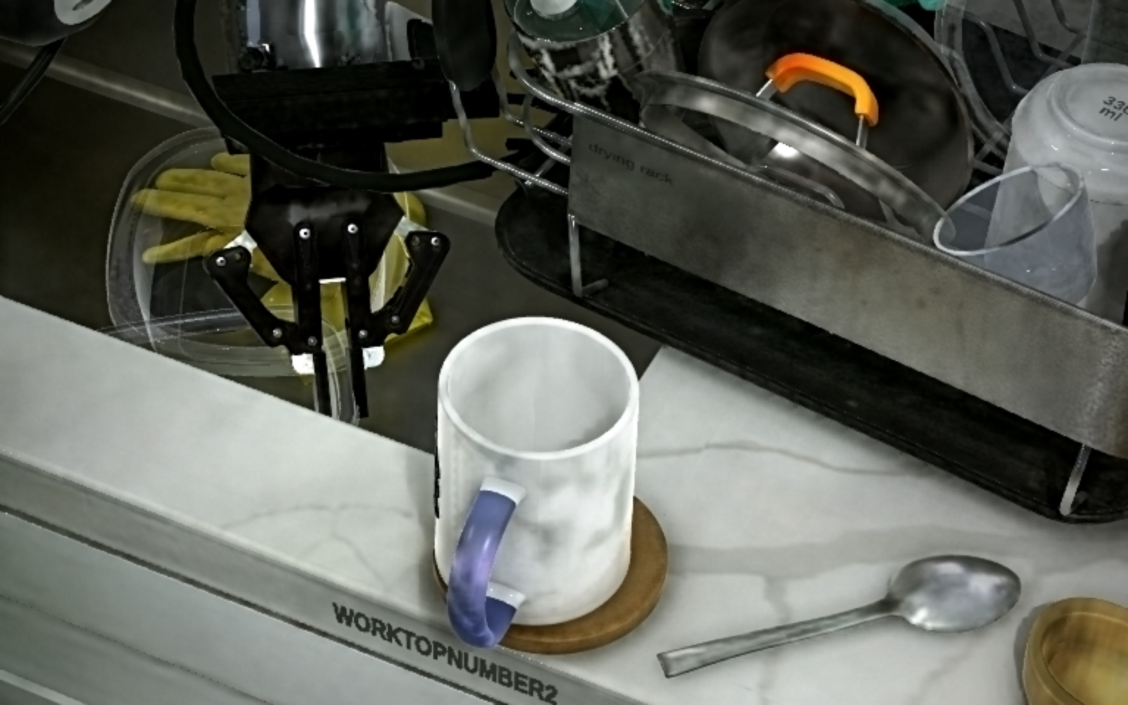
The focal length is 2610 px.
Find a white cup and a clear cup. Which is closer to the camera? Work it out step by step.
White cup: pixel (536, 467), depth ≈ 99.4 cm
Clear cup: pixel (989, 215), depth ≈ 109.3 cm
Compare the depths: 99.4 < 109.3
Answer: white cup
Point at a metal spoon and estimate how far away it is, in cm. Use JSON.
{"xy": [961, 579], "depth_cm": 107.9}
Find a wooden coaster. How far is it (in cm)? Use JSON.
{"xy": [607, 629], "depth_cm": 105.5}
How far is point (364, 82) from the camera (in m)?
1.296
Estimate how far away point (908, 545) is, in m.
1.107
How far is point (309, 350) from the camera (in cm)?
138.3
